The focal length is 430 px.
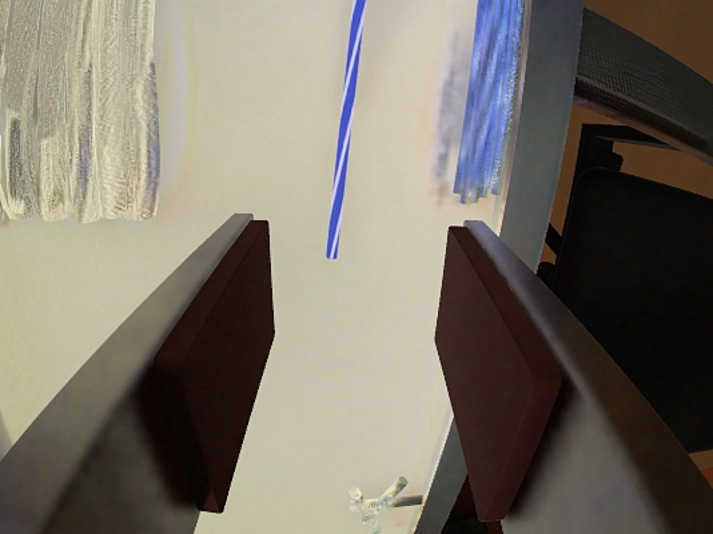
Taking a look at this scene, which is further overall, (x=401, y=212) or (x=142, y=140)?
(x=401, y=212)

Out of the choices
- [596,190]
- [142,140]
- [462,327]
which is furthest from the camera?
[596,190]

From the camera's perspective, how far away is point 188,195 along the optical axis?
11.1cm

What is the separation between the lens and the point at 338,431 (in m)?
0.136

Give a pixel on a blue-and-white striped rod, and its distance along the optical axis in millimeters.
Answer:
[353,71], 98 millimeters

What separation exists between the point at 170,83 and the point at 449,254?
0.086 m

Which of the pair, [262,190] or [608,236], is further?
[608,236]

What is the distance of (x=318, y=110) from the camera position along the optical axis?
0.105 m

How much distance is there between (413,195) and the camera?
0.112m

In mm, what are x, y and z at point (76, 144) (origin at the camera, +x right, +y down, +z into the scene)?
(-75, -33, 97)

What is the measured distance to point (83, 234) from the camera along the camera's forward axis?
0.114m

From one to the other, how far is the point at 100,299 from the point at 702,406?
763 millimetres

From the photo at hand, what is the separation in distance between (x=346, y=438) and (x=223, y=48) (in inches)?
4.89

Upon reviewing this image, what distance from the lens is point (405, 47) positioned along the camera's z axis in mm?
100

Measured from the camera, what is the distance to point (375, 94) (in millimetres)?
104

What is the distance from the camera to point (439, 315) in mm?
77

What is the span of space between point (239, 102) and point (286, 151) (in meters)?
0.018

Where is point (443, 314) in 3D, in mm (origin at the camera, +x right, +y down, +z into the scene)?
(15, 8, 74)
